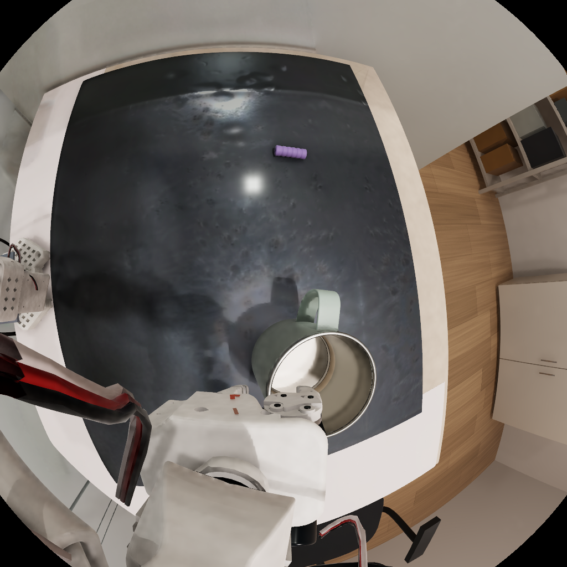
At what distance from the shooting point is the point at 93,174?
208 mm

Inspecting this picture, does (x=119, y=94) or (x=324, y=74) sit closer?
(x=119, y=94)

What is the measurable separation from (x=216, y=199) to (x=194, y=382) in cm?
19.5

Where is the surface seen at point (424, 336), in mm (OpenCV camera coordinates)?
(200, 75, 300)

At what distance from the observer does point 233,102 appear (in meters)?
0.25

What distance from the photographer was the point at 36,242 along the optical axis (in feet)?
0.61

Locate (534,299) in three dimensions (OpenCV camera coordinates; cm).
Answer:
(174.1, 11.0, 104.9)

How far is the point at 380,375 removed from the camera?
279 millimetres

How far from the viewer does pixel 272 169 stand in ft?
0.85

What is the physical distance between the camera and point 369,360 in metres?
0.18

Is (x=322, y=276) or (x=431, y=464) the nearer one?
(x=322, y=276)

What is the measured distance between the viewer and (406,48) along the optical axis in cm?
25.4

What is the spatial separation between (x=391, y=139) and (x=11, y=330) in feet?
2.24

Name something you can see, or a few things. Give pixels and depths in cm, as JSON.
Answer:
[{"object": "grey-green cup", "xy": [288, 360], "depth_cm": 24.1}]

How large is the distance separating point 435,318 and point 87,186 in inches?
19.42

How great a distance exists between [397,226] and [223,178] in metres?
0.23

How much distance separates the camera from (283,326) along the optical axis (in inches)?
8.54

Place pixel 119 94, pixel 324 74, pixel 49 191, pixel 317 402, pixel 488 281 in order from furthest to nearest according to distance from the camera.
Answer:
pixel 488 281
pixel 324 74
pixel 119 94
pixel 49 191
pixel 317 402
